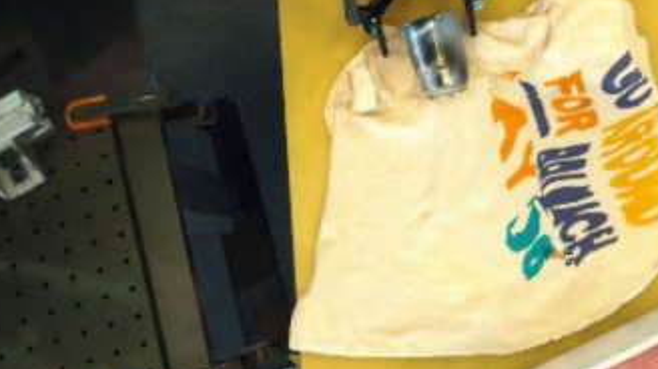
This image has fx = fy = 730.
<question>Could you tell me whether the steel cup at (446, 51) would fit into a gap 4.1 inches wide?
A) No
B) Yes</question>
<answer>B) Yes</answer>
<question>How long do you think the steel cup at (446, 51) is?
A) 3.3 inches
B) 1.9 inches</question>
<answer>A) 3.3 inches</answer>
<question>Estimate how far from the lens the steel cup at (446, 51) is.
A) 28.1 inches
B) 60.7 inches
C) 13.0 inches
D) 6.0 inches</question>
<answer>A) 28.1 inches</answer>
